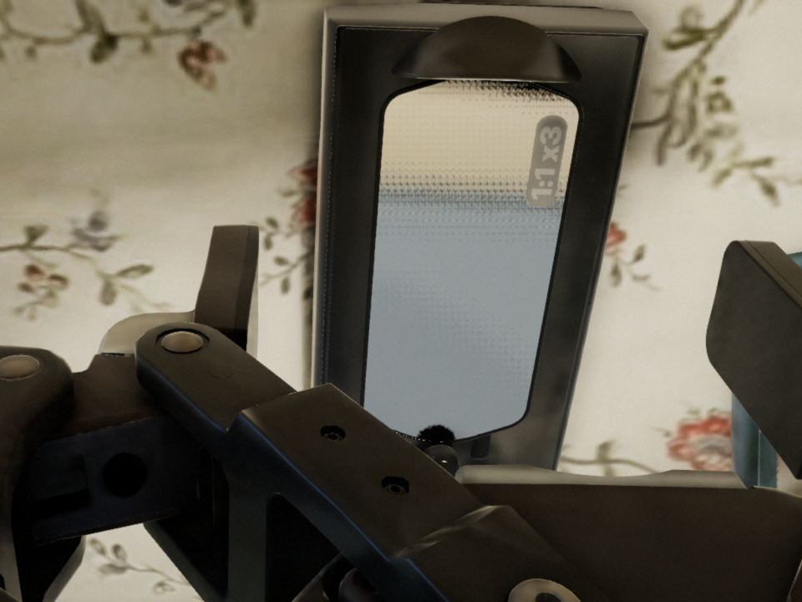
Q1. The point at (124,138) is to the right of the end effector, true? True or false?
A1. false

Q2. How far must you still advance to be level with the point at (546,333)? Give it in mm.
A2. For the fingertips to be even with the point at (546,333), the arm must advance 29 mm.

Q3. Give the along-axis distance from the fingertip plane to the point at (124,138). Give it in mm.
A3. Along where the gripper points, the separation between its tips and the point at (124,138) is 33 mm.

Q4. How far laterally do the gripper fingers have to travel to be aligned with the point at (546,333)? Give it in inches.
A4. To line the gripper up with the point at (546,333), it needs to move 0.8 in right.

